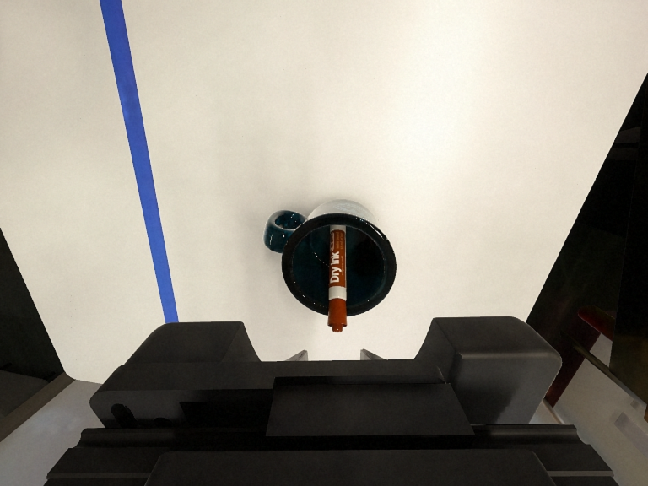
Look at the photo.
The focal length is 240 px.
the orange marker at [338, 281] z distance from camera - 23 cm.
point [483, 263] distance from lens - 29 cm.
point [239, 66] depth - 25 cm.
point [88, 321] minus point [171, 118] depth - 13 cm.
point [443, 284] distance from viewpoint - 31 cm.
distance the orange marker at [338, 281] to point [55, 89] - 39 cm.
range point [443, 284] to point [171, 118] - 38 cm.
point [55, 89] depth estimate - 27 cm.
